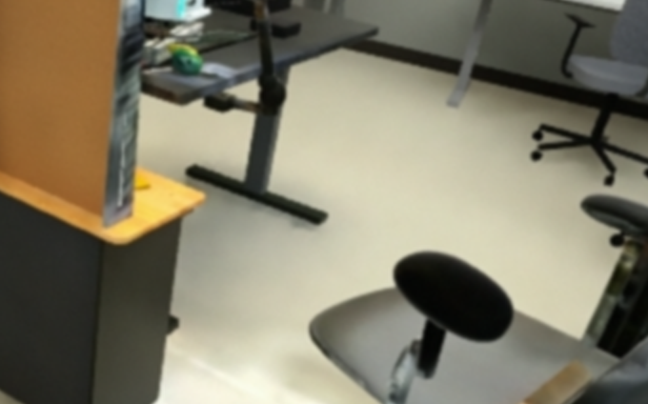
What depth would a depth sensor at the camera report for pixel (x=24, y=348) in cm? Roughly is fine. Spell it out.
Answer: one hundred sixty-three centimetres
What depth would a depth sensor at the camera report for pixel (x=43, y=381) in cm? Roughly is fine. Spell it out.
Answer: one hundred sixty-four centimetres
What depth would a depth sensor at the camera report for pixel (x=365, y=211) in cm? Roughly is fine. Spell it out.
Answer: three hundred twenty-one centimetres
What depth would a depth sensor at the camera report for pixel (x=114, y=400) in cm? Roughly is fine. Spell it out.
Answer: one hundred sixty-seven centimetres
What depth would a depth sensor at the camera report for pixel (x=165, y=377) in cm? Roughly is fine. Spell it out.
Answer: one hundred ninety-six centimetres
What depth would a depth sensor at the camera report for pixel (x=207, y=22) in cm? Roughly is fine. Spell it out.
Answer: two hundred thirty-seven centimetres
